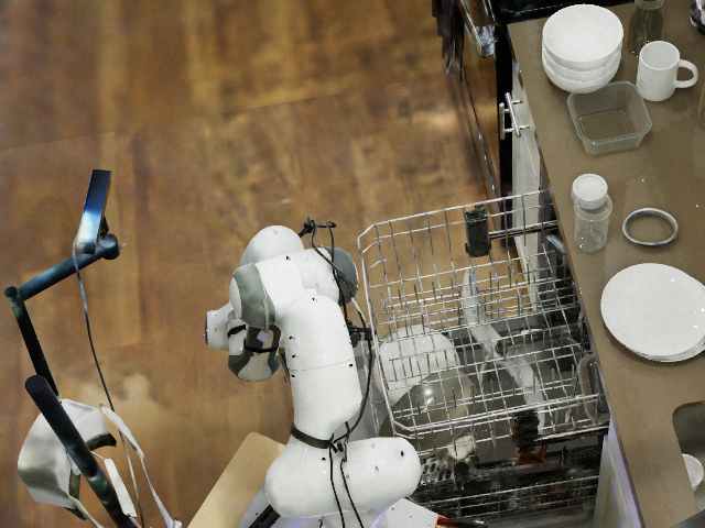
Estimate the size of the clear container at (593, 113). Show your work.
Real span: about 14.9 cm
Opposite edges: (575, 125), (647, 110)
Span in pixels = sqrt((647 - 575)^2 + (125 - 110)^2) = 74 px
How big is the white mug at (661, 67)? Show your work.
Real span: about 11.7 cm
Opposite edges: (648, 43), (674, 91)
Span in pixels = sqrt((674 - 648)^2 + (91 - 43)^2) = 55 px
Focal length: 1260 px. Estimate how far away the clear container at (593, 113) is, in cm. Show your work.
Depth = focal length * real span / span in pixels = 1260 * 14.9 / 74 = 253.7 cm
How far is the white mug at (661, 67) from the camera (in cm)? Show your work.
Depth = focal length * real span / span in pixels = 1260 * 11.7 / 55 = 268.0 cm
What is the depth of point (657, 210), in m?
2.479
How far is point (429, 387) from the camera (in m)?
2.810
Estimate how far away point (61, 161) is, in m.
3.943
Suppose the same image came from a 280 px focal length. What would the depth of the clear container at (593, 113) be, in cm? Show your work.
Depth = focal length * real span / span in pixels = 280 * 14.9 / 74 = 56.4 cm
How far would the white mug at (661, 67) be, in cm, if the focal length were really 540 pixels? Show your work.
Depth = focal length * real span / span in pixels = 540 * 11.7 / 55 = 114.9 cm
